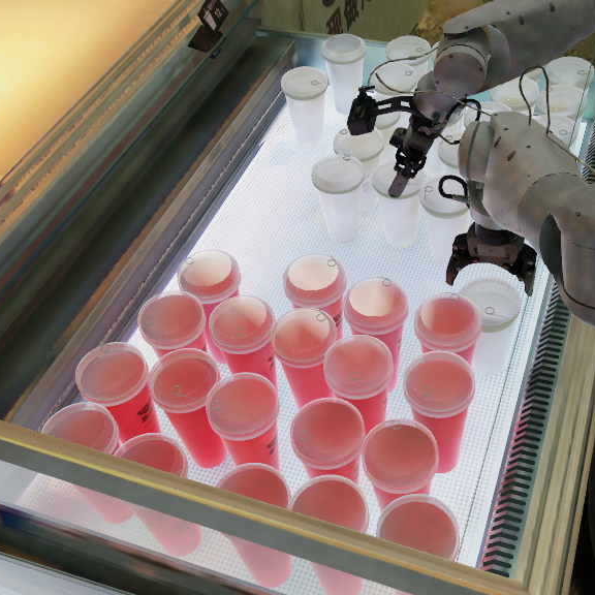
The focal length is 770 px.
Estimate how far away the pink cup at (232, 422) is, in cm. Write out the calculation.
True size ~ 8.3 cm
Edges: (208, 423), (276, 422)
Size in pixels = sqrt((276 - 208)**2 + (423 - 422)**2) = 68 px
Distance from the camera = focal length * true size / size in pixels = 770 * 8.3 / 68 = 94.0 cm
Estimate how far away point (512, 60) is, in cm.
111.3
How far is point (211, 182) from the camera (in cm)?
147.0
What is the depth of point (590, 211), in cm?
64.5
